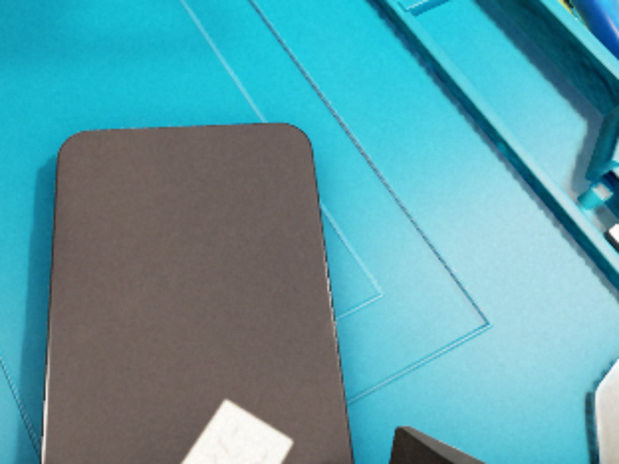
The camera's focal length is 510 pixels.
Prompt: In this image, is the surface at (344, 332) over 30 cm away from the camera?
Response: No

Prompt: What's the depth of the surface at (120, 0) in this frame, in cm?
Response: Around 17.8 cm.

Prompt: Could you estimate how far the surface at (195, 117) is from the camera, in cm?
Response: Around 16.4 cm.

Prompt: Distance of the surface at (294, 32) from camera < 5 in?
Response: No

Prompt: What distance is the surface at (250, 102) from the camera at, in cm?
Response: Somewhere near 16.9 cm.

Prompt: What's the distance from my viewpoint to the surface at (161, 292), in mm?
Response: Looks like 128 mm.

